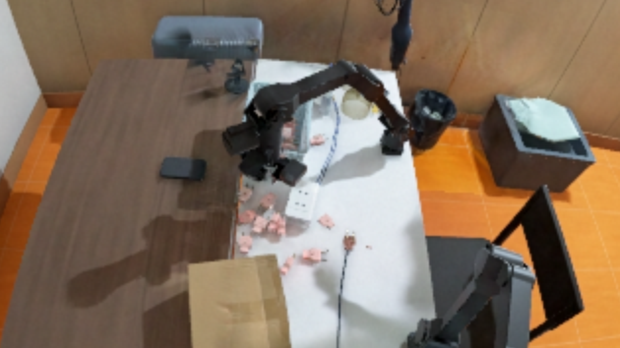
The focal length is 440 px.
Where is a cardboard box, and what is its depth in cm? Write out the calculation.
Location: (219, 307)
Edge pixels: (191, 321), (287, 313)
Apparent size = √((287 - 191)² + (321 - 313)²) = 96 px
Actual size ≈ 20.1 cm
Distance = focal length × actual size / apparent size = 440 × 20.1 / 96 = 92.1 cm
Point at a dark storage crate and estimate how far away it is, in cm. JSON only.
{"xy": [508, 134], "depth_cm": 203.1}
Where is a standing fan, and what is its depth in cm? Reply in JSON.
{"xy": [400, 38], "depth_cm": 162.0}
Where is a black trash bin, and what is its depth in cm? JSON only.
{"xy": [428, 134], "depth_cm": 215.9}
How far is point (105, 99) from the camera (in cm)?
136.1
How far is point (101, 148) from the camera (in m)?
1.24
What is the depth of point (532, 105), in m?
2.10
